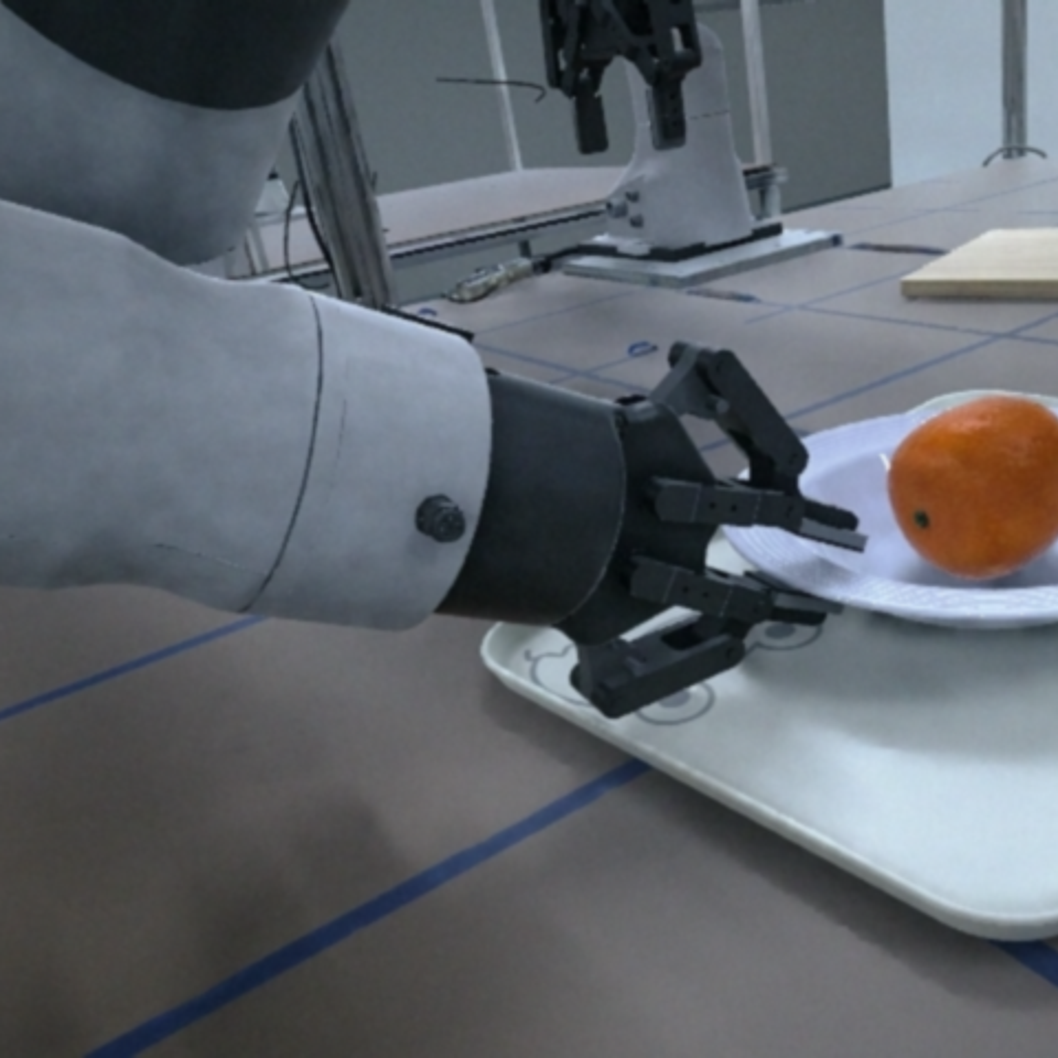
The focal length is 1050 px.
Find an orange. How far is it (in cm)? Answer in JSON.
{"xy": [944, 479], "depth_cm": 40.6}
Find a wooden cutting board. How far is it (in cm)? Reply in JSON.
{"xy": [1052, 263], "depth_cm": 93.8}
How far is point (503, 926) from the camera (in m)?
0.304
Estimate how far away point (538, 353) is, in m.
0.957
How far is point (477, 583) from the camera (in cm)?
29.1
